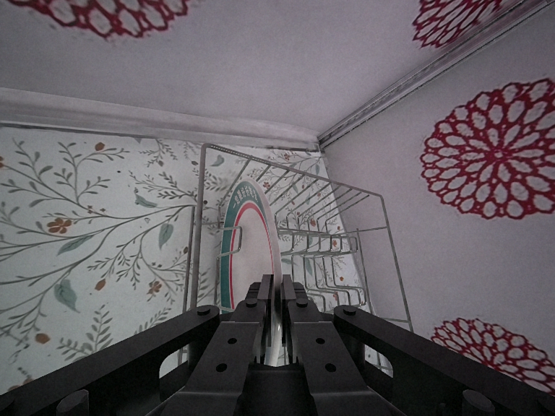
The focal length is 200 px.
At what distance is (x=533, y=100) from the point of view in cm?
29.0

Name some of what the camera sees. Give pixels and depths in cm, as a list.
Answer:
- metal wire dish rack (197,216): 16.2 cm

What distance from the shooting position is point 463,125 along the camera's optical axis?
0.348 metres

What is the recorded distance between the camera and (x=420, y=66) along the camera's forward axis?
353 mm

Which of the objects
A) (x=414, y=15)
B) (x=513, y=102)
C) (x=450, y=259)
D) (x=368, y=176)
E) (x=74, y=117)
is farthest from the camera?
(x=368, y=176)

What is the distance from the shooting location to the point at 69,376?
0.049 metres

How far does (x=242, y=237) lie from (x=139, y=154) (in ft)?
0.553

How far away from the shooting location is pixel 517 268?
32.4 cm

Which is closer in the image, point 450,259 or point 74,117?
point 74,117

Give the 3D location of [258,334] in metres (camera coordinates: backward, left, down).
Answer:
(-0.062, 0.006, 0.039)

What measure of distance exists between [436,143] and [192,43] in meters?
0.426

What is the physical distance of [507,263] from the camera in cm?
33.1

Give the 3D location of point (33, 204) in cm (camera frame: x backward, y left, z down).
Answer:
(-18.6, 22.6, -0.4)

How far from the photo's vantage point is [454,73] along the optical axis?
1.136 ft

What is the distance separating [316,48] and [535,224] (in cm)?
41.6

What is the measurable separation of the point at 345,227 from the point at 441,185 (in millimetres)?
204

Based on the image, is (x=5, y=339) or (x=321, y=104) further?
(x=321, y=104)

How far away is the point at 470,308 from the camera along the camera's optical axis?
374 mm
